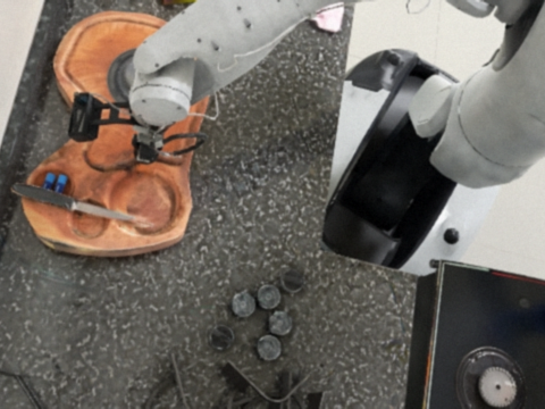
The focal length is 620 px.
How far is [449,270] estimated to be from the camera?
1257mm

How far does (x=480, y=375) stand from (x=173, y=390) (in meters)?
0.584

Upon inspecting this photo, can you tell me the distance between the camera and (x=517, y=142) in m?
1.200

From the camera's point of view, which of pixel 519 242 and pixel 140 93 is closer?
pixel 140 93

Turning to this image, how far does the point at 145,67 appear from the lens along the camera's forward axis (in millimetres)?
773

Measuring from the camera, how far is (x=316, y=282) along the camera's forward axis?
1.159 metres

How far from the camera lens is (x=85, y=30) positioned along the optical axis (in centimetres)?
113.4

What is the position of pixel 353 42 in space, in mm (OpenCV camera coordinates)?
(310, -620, 2400)

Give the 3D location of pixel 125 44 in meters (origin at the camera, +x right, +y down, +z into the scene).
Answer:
(-0.272, -0.296, 1.143)

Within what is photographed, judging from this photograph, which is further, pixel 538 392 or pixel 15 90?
pixel 538 392

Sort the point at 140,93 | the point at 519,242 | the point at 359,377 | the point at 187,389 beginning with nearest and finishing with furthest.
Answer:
the point at 140,93 < the point at 187,389 < the point at 359,377 < the point at 519,242

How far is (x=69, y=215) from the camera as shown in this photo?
3.415 ft

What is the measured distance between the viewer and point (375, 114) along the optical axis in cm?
189.5

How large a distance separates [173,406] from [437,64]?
6.105 ft

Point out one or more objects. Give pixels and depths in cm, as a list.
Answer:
- pan support (236, 377): 102.8 cm
- black handled knife (58, 200): 102.8 cm
- large burner ring (120, 59): 112.9 cm

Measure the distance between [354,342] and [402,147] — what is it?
34.91 inches

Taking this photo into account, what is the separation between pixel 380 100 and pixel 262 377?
1088mm

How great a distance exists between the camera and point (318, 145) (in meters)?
1.237
